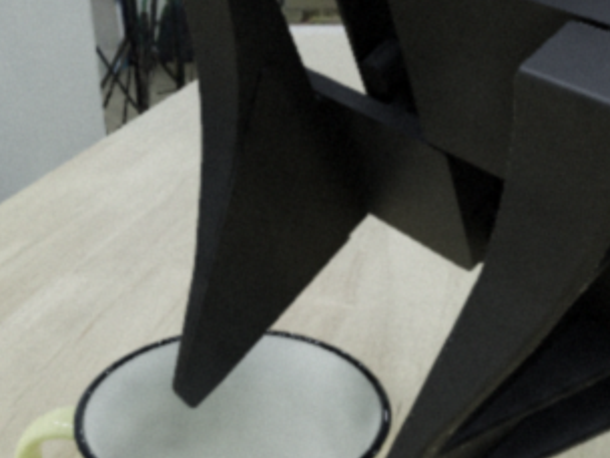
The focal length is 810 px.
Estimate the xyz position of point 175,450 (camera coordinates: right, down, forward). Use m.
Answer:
(-0.047, 0.081, 0.286)

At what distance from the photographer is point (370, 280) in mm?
526

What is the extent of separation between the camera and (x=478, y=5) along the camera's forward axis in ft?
0.470

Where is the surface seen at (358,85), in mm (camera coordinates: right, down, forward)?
(64, -178, 1063)

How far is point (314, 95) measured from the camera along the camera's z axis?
211 mm

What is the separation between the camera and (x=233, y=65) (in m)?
0.189

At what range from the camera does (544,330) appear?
146 millimetres

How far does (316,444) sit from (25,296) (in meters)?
0.292

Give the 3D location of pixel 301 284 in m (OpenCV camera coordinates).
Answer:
(-0.001, 0.016, 0.238)

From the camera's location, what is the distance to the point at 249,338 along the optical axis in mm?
231

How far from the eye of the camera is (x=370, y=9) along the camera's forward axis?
0.208 m

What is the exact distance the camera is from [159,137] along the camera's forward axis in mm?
857

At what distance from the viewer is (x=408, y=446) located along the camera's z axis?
0.165m

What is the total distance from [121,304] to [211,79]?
32.3 centimetres
